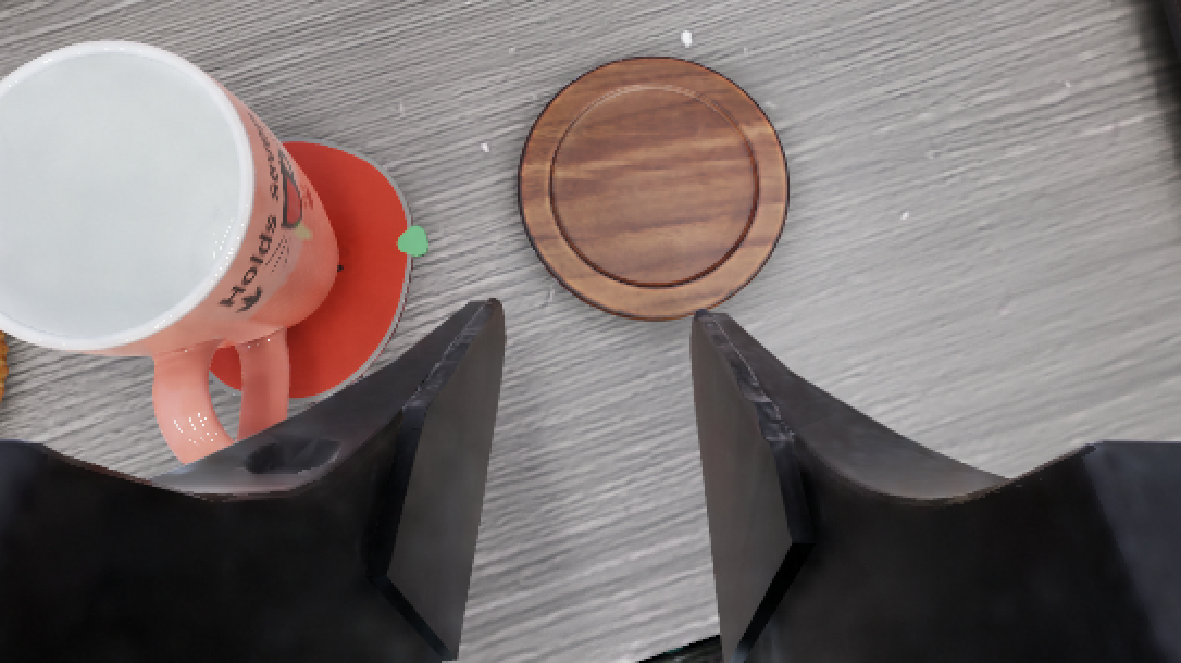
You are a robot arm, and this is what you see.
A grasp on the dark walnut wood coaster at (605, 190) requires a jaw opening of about 3.5 inches.
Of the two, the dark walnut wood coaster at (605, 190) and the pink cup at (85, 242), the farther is the dark walnut wood coaster.
